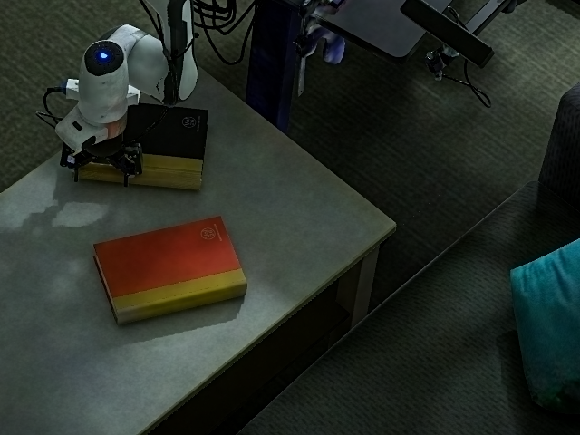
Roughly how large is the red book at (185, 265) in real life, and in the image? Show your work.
True span ≈ 24.8 cm
Endpoints: (103, 285), (235, 254)
Apparent span = √((235 − 103)² + (285 − 254)²) = 136 px
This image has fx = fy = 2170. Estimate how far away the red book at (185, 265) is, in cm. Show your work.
Distance from the camera = focal length × true span / apparent span = 2170 × 24.8 / 136 = 395.7 cm
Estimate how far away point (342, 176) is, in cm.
467.5
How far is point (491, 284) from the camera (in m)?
3.993
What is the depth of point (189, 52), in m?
3.794
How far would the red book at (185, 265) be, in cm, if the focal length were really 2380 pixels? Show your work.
Distance from the camera = focal length × true span / apparent span = 2380 × 24.8 / 136 = 434.0 cm
